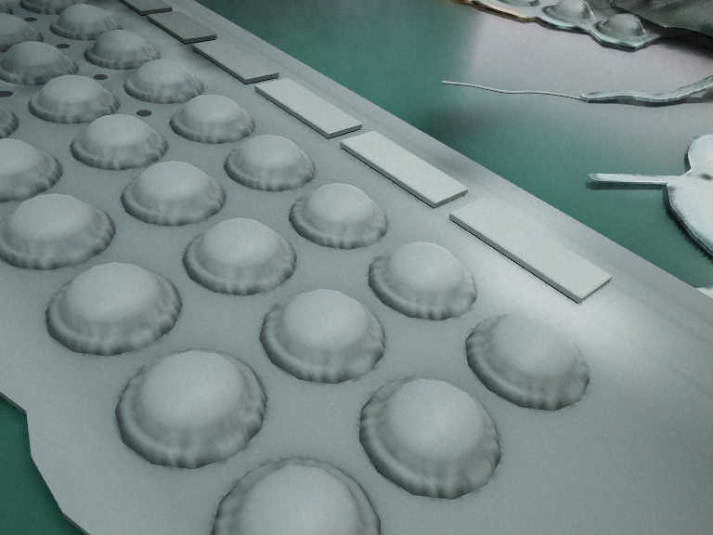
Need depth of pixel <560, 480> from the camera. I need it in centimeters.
8.3 centimeters
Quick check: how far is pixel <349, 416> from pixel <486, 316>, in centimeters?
3.3 centimeters
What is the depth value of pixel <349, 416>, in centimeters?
8.7 centimeters
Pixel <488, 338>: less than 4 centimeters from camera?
no
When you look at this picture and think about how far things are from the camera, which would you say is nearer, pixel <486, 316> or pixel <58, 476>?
pixel <58, 476>
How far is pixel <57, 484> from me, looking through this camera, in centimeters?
7.4 centimeters
